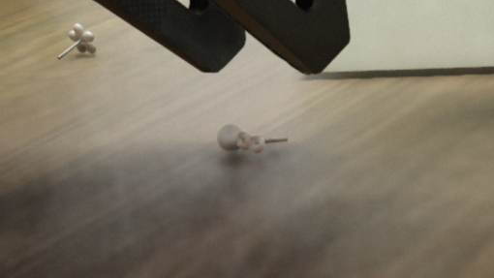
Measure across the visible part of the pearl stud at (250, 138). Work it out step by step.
Real span ≈ 1.7 cm
Edges: (217, 137), (287, 140)
Apparent span = √((287 − 217)² + (140 − 137)²) = 70 px
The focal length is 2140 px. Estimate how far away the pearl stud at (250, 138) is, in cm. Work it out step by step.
Depth = focal length × real span / apparent span = 2140 × 1.7 / 70 = 52.0 cm
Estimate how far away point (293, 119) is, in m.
0.55
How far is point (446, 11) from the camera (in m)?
0.58
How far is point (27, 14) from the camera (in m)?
0.78
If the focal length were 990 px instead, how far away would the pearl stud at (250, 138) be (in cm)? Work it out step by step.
Depth = focal length × real span / apparent span = 990 × 1.7 / 70 = 24.0 cm
